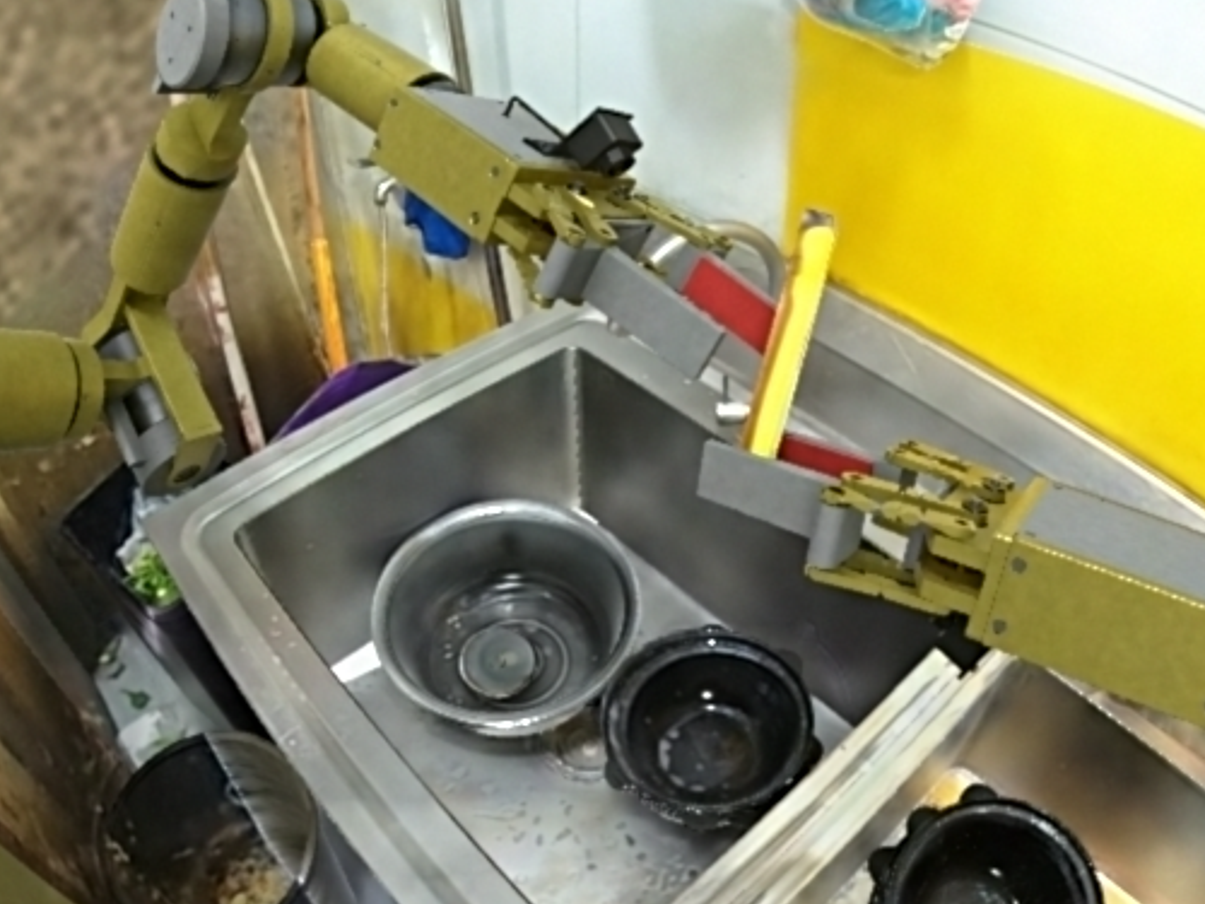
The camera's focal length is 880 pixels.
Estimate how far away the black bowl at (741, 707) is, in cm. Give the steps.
Actual span ≈ 19.5 cm
Opposite edges: (600, 719), (813, 719)
Span in pixels = 813 − 600 = 213 px
Distance = focal length × actual span / span in pixels = 880 × 19.5 / 213 = 80.6 cm
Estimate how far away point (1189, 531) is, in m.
0.31
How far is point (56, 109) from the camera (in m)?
0.97
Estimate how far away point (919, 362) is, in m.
0.72
